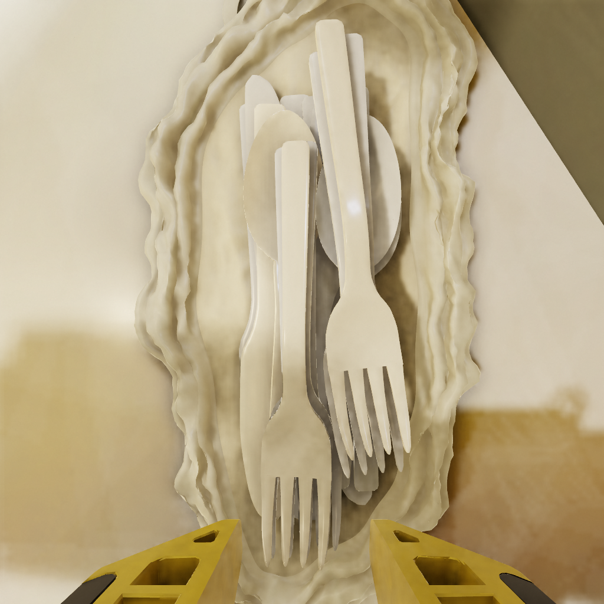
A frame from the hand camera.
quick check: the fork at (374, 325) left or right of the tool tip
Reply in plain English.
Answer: The fork at (374, 325) is positioned to the gripper's right.
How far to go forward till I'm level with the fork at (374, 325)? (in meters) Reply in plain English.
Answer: The along-axis distance from the fingertips to the fork at (374, 325) works out to 0.019 meters.
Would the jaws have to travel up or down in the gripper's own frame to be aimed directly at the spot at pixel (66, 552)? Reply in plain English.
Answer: In the gripper's own frame, the vertical direction toward the spot at pixel (66, 552) is down.
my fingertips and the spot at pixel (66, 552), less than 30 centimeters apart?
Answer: yes
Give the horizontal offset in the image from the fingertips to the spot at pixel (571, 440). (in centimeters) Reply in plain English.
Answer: The arm's lateral step to align the jaws with the spot at pixel (571, 440) is 11.4 centimeters right.
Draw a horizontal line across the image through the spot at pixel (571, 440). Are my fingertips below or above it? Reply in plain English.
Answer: The fingertips appear below the spot at pixel (571, 440) in the image.
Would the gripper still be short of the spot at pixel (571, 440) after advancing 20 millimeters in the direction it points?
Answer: yes
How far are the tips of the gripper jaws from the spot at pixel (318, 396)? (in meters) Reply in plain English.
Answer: Measured from the fingertips, the spot at pixel (318, 396) is 0.041 meters away.
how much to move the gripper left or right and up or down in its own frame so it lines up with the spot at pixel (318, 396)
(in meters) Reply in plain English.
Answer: The alignment correction needed for the spot at pixel (318, 396) in the gripper's frame is 0.005 meters right and 0.031 meters up.
